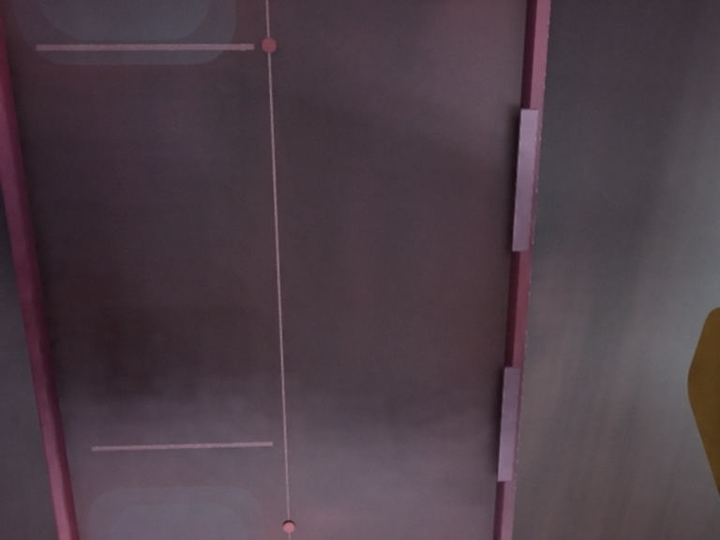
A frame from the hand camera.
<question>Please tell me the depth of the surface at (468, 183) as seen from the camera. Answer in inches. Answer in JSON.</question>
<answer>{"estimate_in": 3.6}</answer>
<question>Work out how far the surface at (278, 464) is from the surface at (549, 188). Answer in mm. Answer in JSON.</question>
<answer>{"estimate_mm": 79}</answer>
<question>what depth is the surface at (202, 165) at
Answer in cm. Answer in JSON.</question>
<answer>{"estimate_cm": 9.0}</answer>
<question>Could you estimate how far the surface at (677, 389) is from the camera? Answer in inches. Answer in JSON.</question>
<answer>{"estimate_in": 6.0}</answer>
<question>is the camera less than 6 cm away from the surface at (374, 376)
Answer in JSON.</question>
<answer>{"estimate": false}</answer>
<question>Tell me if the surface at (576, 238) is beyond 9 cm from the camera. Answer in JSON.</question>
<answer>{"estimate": true}</answer>
